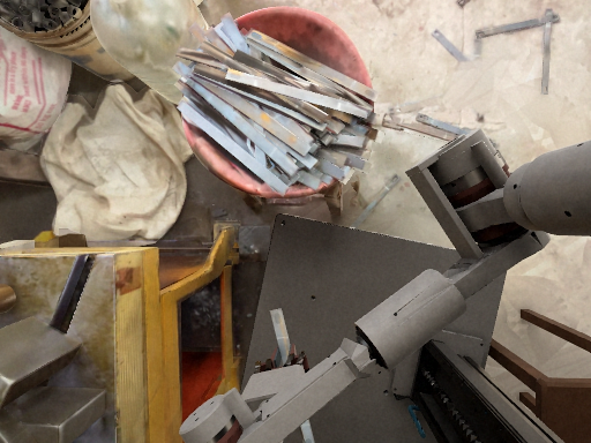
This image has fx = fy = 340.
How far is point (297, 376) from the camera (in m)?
0.464
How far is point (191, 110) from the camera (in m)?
0.663
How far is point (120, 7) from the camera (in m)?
0.790
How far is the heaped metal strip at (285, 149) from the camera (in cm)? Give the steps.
Real size ≈ 11.1 cm
Opposite edges: (265, 138), (316, 166)
Size in the image = √((316 - 265)² + (166 - 138)²) = 58 px
Distance from the camera = focal length × real size / size in the image = 340 × 11.1 / 58 = 65.1 cm
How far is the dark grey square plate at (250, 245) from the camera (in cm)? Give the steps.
Real size ≈ 11.4 cm
Opposite edges: (250, 226), (250, 261)
Size in the image = 261 - 226 = 35 px
Distance from the camera = focal length × real size / size in the image = 340 × 11.4 / 35 = 110.7 cm
